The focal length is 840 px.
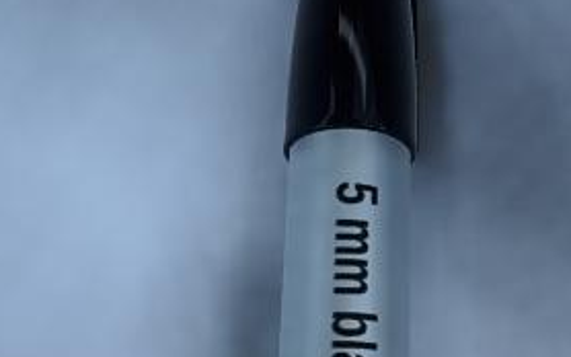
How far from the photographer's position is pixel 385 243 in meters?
0.130

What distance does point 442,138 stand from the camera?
169mm

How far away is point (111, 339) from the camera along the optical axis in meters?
0.175

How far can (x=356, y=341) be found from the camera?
0.401ft

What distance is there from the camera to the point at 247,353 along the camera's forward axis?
17.2cm

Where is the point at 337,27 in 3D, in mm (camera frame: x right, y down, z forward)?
(9, -25, 143)

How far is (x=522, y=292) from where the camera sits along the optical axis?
0.546ft

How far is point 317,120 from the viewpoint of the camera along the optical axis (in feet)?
0.451

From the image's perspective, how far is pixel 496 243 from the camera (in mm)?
167

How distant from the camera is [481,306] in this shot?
0.167 metres
